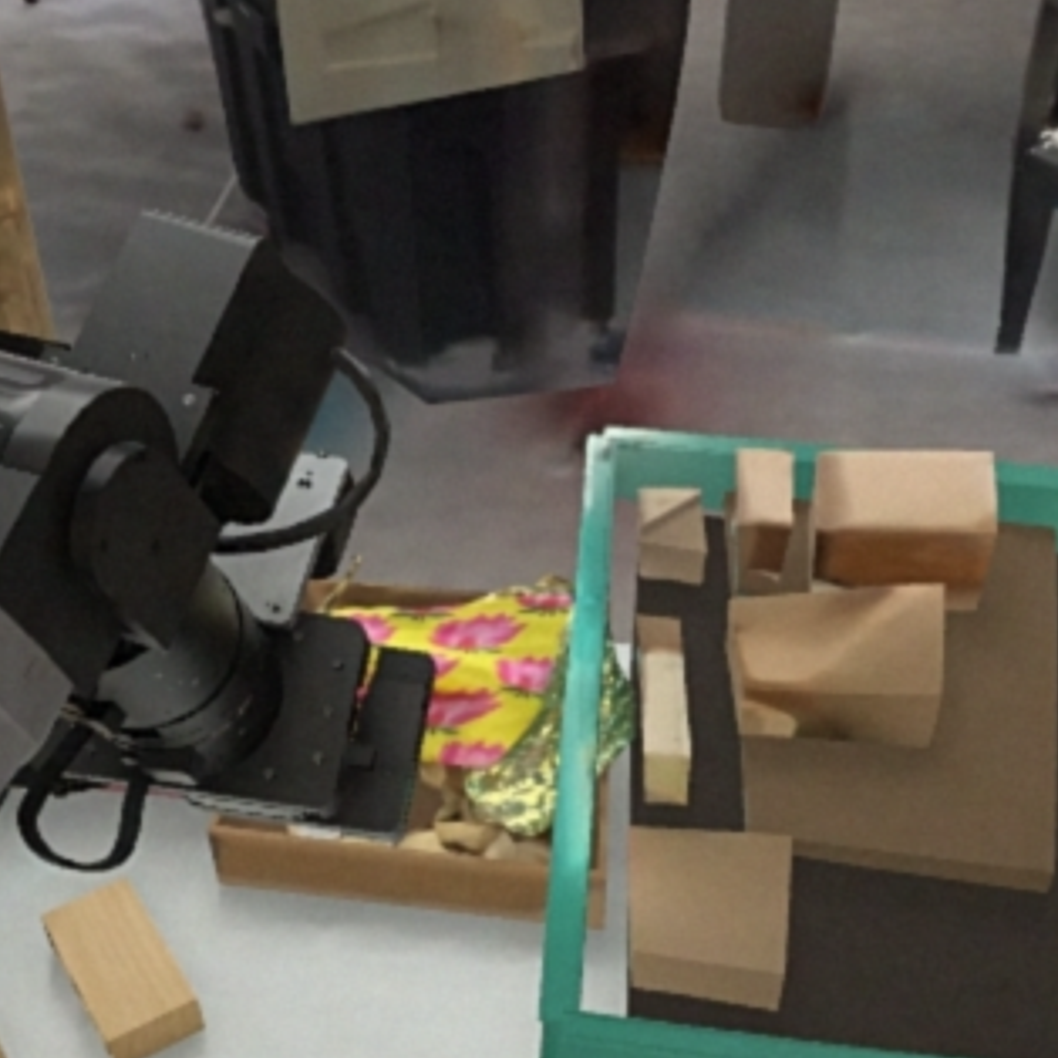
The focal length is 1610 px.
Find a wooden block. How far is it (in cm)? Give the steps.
Pixel: (156, 999)
Edges: (77, 994), (168, 949)
Size in the image = √((168 - 77)² + (994 - 949)²) = 102 px
Actual size ≈ 5.3 cm
Depth = focal length × actual size / size in the image = 1610 × 5.3 / 102 = 83.7 cm
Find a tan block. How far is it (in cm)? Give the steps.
Pixel: (854, 689)
Edges: (727, 665), (942, 665)
Size in the image = 942 - 727 = 215 px
Actual size ≈ 10.7 cm
Depth = focal length × actual size / size in the image = 1610 × 10.7 / 215 = 80.1 cm
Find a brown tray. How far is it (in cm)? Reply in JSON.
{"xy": [517, 884], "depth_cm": 91.7}
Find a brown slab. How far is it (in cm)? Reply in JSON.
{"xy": [999, 783], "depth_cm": 80.2}
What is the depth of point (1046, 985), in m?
0.752
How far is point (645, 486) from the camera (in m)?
0.966
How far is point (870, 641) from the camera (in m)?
0.813
